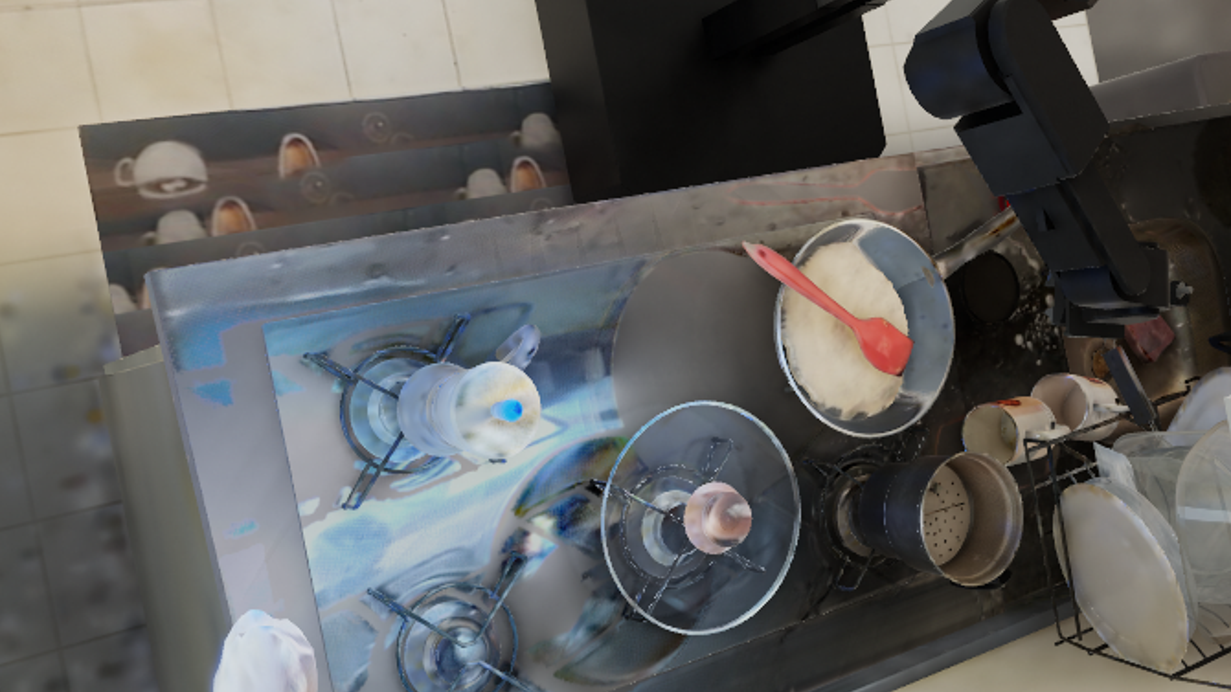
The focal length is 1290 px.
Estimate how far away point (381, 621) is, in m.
1.285
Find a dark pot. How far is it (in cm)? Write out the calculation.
Pixel: (882, 522)
Endpoints: (859, 521), (1023, 521)
Apparent size = 1023 - 859 = 164 px
Actual size ≈ 18.3 cm
Distance = focal length * actual size / apparent size = 1290 * 18.3 / 164 = 143.9 cm
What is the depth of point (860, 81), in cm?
257.5
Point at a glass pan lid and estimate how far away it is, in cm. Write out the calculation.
Pixel: (713, 518)
Endpoints: (623, 596), (779, 440)
Apparent size = sqrt((779 - 623)^2 + (596 - 440)^2) = 221 px
Actual size ≈ 24.9 cm
Distance = focal length * actual size / apparent size = 1290 * 24.9 / 221 = 145.3 cm
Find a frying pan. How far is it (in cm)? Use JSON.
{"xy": [930, 334], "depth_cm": 155.7}
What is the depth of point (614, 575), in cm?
134.7
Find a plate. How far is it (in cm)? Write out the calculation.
Pixel: (1138, 628)
Endpoints: (1073, 484), (1167, 671)
Apparent size = sqrt((1167 - 1073)^2 + (671 - 484)^2) = 209 px
Actual size ≈ 21.5 cm
Distance = focal length * actual size / apparent size = 1290 * 21.5 / 209 = 132.7 cm
